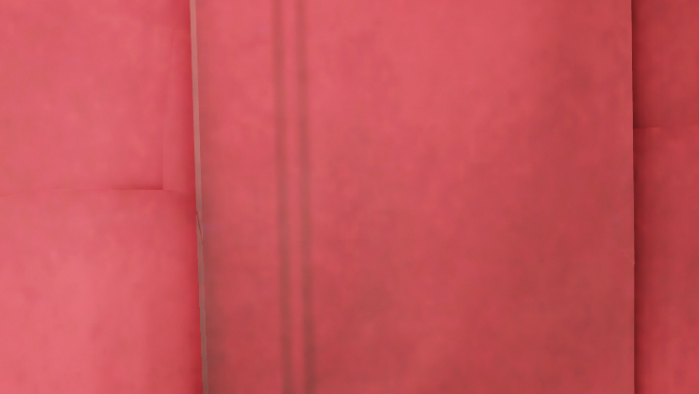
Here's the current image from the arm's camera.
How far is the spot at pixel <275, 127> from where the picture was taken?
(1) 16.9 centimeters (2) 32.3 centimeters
1
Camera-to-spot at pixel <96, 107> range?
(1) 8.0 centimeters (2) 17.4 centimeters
2
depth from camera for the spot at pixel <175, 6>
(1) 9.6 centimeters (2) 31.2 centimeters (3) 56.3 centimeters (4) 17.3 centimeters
4
